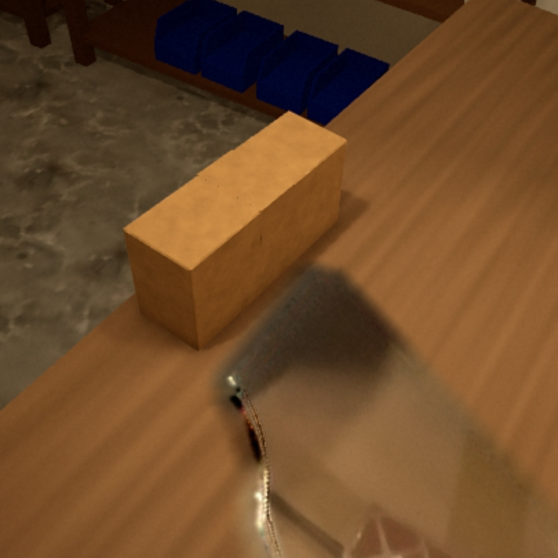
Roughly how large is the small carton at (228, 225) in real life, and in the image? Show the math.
Real span: about 21.1 cm
Opposite edges: (139, 310), (329, 131)
Span in pixels = sqrt((329 - 139)^2 + (310 - 131)^2) = 261 px
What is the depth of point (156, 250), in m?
0.459
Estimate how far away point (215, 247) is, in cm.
46.6
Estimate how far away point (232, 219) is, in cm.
48.6
